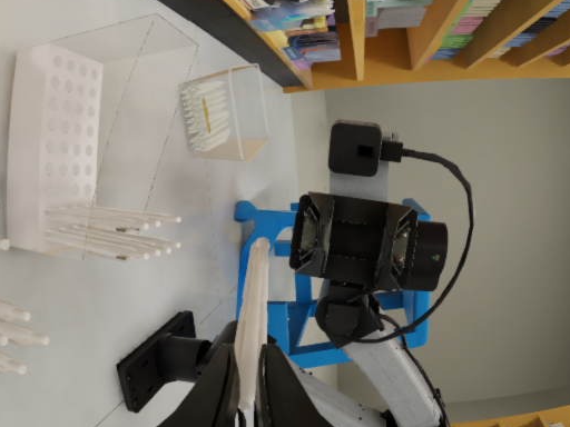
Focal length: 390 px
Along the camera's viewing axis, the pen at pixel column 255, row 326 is 10.7 cm out.
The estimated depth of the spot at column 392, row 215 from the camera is 27.5 cm.
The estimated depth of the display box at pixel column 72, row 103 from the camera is 24.8 cm.
